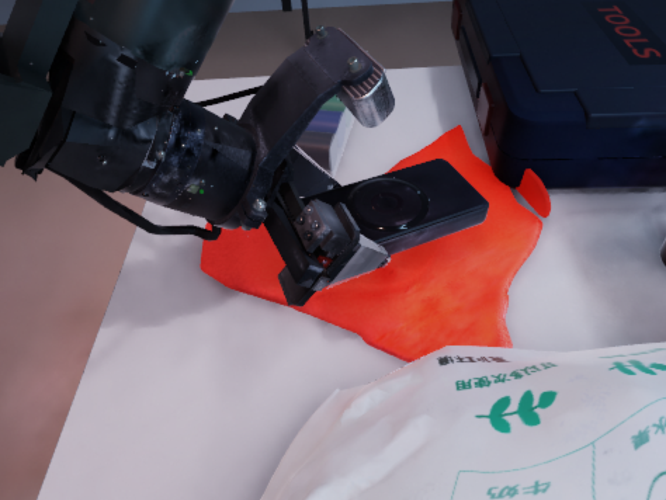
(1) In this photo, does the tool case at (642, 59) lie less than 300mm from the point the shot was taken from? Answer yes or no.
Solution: No.
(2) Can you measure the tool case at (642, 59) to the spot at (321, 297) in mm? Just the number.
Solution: 374
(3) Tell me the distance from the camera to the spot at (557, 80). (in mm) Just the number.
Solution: 405
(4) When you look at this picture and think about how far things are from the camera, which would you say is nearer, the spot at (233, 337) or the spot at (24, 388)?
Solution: spot at (233, 337)
